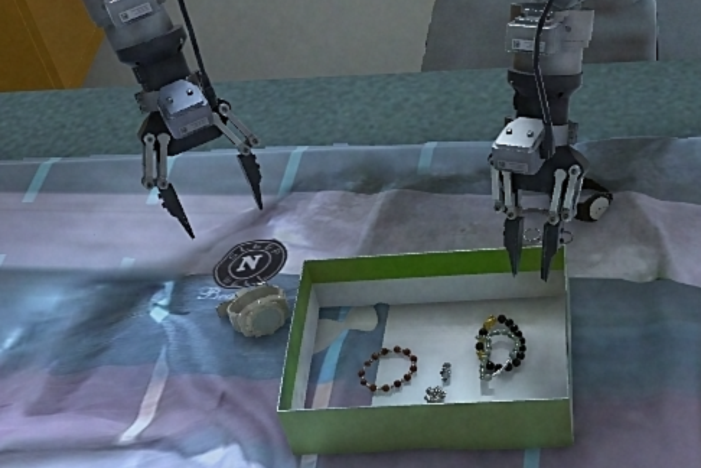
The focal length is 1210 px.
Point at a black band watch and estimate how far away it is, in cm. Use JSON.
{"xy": [590, 208], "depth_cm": 132.6}
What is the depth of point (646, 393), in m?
1.173
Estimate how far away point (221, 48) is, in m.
2.511
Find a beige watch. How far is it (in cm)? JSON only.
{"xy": [247, 318], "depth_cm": 126.2}
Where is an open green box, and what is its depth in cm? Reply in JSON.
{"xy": [443, 298], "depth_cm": 128.2}
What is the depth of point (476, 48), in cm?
195.3
